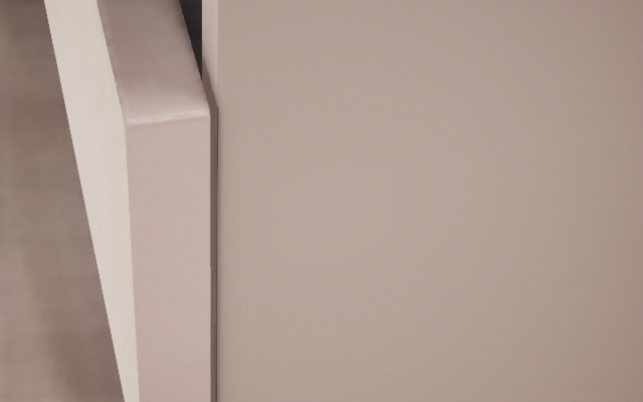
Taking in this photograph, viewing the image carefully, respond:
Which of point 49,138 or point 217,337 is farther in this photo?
point 49,138

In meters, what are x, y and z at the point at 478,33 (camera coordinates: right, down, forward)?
(0.034, -0.036, 0.370)

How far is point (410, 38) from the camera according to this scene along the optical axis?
36.6 cm

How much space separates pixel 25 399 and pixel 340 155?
393mm

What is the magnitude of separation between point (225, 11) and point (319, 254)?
84mm

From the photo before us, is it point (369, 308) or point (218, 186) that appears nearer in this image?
point (218, 186)

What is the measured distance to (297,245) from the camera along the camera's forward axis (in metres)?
0.407

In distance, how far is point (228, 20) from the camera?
0.350 m

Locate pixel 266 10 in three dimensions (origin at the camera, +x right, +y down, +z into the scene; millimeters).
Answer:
(-11, -39, 350)

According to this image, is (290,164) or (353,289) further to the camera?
(353,289)

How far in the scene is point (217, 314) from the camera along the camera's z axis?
1.376 feet

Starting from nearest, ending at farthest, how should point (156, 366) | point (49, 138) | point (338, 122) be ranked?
point (338, 122) → point (156, 366) → point (49, 138)

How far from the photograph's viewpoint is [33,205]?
822 mm

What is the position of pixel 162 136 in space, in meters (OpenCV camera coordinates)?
(-0.034, -0.014, 0.366)

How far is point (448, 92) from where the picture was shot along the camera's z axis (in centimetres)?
38.1

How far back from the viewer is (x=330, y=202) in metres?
0.398

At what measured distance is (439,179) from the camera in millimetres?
402

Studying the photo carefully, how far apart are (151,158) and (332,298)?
0.248ft

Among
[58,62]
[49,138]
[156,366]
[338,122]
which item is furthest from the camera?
[49,138]

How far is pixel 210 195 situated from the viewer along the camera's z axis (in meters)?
0.399

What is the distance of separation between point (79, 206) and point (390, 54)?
18.69 inches

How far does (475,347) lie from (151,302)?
97 mm

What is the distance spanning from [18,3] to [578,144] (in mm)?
571
